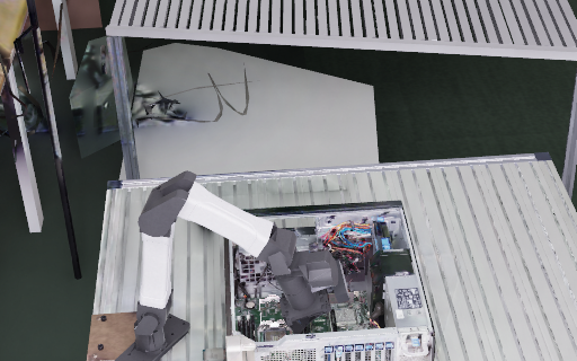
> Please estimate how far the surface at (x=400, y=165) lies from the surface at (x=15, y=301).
Around 1.59 m.
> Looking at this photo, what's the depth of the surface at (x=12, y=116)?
It's 3.88 m away.
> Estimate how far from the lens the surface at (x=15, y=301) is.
I'd say 3.87 m.
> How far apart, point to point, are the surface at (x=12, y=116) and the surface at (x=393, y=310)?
The distance is about 2.05 m.
